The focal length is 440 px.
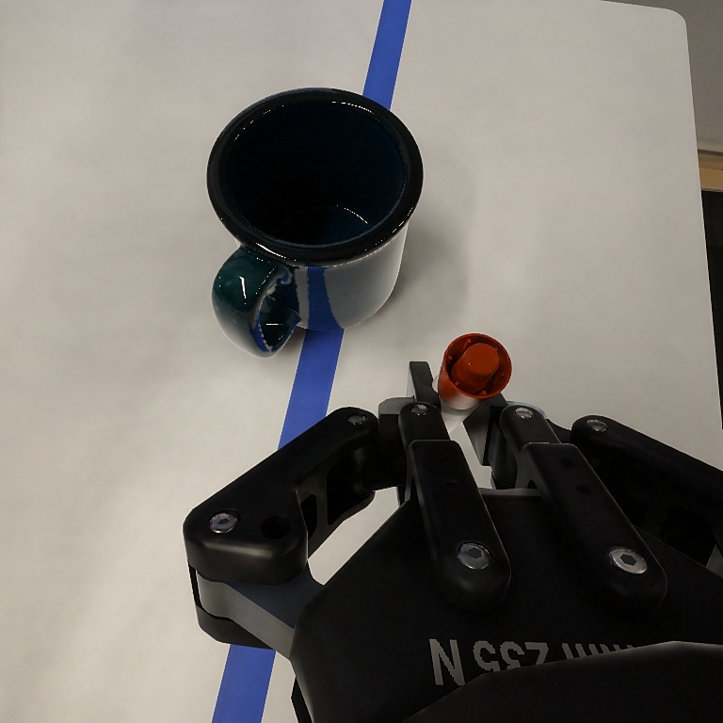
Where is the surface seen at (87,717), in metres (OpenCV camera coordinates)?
(-0.134, 0.174, 0.216)

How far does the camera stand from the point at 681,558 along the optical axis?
8.2 centimetres

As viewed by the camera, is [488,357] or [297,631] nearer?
[297,631]

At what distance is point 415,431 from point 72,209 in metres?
0.318

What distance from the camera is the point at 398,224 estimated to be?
0.201 metres

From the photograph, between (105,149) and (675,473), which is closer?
(675,473)

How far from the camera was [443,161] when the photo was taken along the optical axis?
13.02 inches

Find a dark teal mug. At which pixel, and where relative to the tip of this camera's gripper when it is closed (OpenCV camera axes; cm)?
[333,264], offset (-4.4, -5.3, 2.5)

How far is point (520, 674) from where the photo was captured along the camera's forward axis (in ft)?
0.137

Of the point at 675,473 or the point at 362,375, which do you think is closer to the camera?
the point at 675,473

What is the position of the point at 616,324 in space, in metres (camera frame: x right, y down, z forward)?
(0.166, -0.024, 0.290)

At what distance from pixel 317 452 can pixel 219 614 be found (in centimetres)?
3.8

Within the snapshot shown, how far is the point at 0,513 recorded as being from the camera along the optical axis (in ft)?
0.807

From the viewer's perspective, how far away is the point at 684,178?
0.329 m

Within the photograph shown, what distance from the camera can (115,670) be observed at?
223mm

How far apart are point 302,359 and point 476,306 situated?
0.390 feet

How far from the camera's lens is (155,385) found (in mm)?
271

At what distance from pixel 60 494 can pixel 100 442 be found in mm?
33
